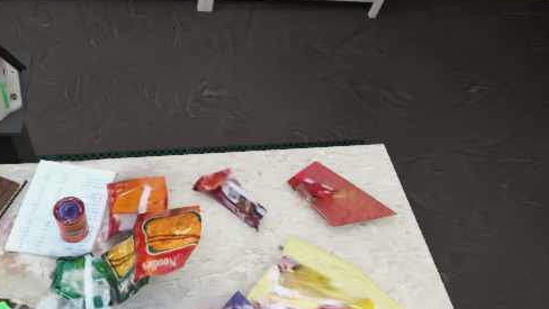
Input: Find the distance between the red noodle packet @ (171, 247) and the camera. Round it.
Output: about 31in
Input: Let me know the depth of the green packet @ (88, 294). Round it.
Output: about 32in
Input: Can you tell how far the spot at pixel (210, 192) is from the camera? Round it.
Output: about 39in
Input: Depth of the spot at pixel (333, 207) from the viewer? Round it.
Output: about 41in
